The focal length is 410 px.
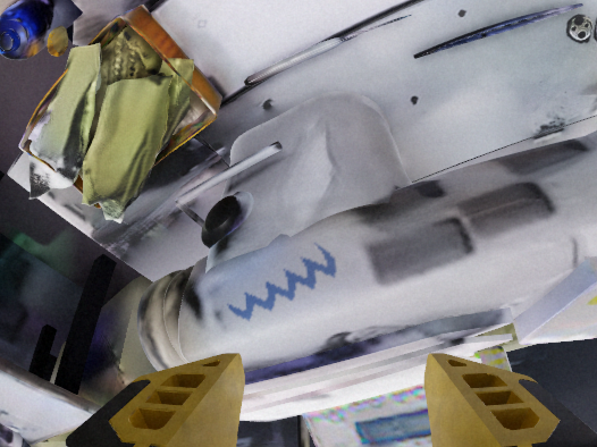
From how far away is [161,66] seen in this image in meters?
0.30

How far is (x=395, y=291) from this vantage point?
0.20m

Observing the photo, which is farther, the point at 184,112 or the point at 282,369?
the point at 184,112

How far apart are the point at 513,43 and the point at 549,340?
0.25 m

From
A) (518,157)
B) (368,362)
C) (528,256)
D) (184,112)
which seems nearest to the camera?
(528,256)

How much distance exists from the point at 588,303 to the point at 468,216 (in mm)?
79

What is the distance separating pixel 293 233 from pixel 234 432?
153 mm

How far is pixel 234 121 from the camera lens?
14.96 inches

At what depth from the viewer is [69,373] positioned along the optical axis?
1290mm

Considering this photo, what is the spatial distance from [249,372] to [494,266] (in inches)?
6.83

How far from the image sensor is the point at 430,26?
302mm

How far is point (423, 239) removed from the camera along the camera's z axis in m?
0.20

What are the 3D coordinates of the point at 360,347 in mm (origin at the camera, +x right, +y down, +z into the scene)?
(36, 72, 226)

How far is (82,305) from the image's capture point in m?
1.50

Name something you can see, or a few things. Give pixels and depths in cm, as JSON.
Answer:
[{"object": "cardboard box", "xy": [145, 28], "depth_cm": 28.4}, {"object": "white sewing machine", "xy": [342, 159], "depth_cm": 27.3}, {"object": "small white box", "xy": [577, 318], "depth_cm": 17.9}]

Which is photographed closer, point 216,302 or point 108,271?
point 216,302

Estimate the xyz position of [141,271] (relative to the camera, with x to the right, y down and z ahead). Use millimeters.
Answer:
(-225, 62, 550)

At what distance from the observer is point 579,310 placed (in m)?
0.17
